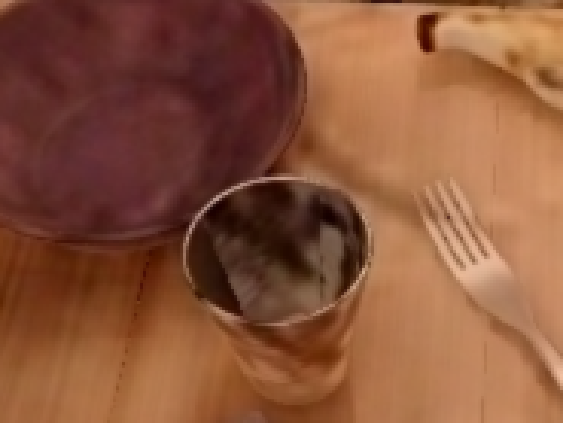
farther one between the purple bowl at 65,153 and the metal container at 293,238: the purple bowl
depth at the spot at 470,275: 23 inches
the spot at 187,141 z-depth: 25 inches
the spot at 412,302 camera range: 23 inches
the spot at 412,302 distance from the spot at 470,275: 1 inch
